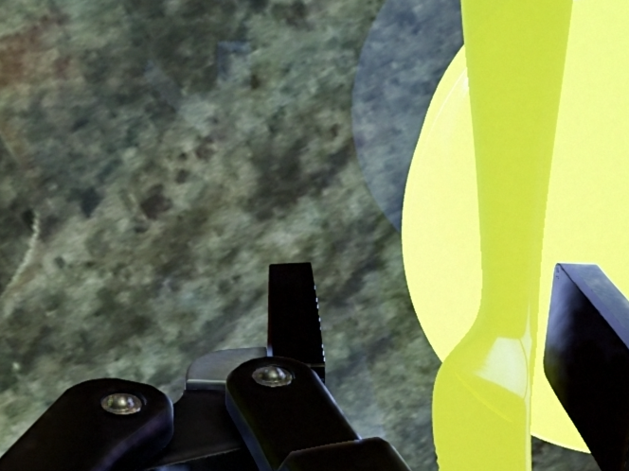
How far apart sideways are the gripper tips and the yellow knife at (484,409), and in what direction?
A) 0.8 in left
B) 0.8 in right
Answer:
B) 0.8 in right
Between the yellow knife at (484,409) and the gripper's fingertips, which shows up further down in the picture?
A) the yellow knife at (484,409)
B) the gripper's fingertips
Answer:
A) the yellow knife at (484,409)
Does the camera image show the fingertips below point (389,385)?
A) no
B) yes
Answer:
A) no
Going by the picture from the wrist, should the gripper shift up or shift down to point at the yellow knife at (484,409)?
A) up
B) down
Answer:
B) down
